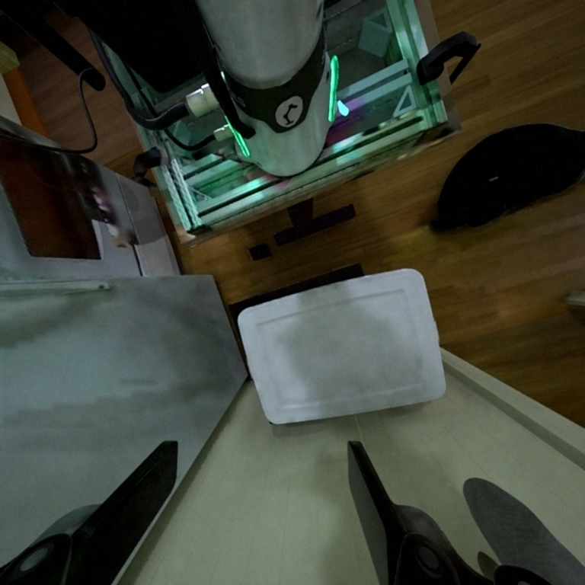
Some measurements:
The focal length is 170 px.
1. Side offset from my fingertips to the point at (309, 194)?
Right by 5.1cm.
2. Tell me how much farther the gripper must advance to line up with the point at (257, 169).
23.7cm.
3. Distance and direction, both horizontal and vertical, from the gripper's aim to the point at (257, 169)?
Left by 5.9cm, then up by 36.1cm.
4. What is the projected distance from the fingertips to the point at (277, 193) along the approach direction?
21.1cm.
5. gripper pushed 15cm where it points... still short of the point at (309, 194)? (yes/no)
Yes.
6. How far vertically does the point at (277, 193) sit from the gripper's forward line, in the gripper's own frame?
Up by 29.0cm.
